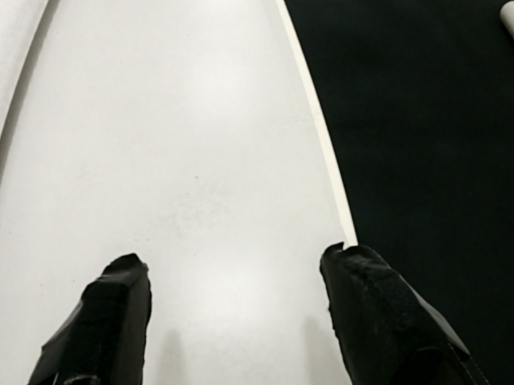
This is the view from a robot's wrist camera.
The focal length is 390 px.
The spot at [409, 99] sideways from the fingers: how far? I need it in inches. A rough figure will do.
Approximately 6 inches right.
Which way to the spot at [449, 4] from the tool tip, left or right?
Right, as far as I can tell.
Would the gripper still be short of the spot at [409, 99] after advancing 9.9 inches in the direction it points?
No
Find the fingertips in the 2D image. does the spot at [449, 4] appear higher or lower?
The spot at [449, 4] is higher in the 2D image.
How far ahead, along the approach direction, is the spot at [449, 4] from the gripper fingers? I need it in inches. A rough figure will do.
Around 9 inches to go.
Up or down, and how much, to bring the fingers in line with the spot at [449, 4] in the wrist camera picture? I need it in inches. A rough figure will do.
Shift 5 inches up to line up.
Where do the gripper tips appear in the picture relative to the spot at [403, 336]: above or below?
The gripper tips appear above the spot at [403, 336] in the picture.
